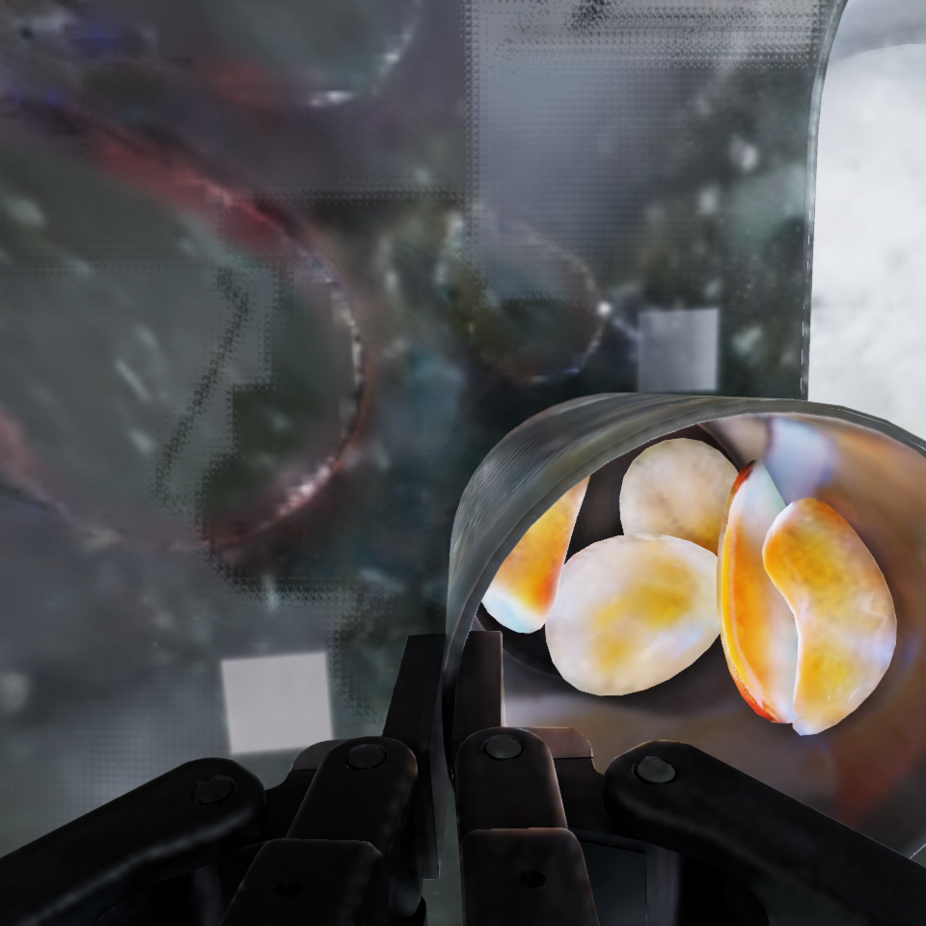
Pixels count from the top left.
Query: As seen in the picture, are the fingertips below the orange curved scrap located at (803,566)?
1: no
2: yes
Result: 2
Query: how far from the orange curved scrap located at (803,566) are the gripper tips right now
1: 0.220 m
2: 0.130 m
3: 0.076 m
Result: 3
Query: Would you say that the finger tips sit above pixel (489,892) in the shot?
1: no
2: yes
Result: 2
